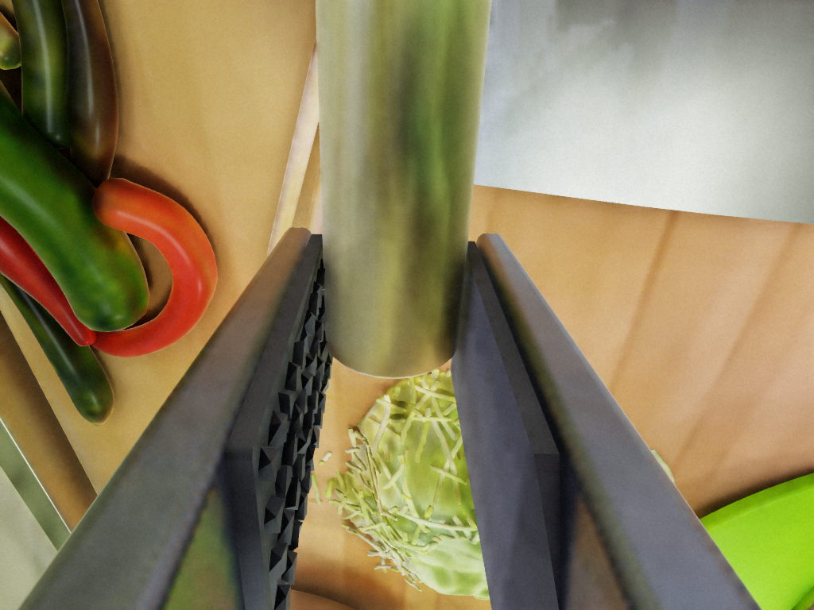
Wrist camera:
- Where is the curved red chilli at pixel column 136, row 201 left-right relative to the gripper fingers, and how far?
- 82 mm to the left
- Where is the thin dark chilli at pixel column 91, row 132 left-right relative to the gripper fingers, and how far?
- 91 mm to the left
- Where is the big green chilli at pixel column 83, row 253 left-right relative to the gripper fingers, and how far?
- 100 mm to the left
- Ignoring left-right and up-down, how far ahead of the fingers along the tool axis is the big green chilli at pixel column 83, row 253?
- 87 mm
- How much up or down, in tool terms, separates the jaws' aim from the thin dark chilli at pixel column 91, row 132?
- 14 mm up
- Robot, how far forward along the gripper's axis is the thin dark chilli at pixel column 91, row 132 from your fingertips?
- 93 mm
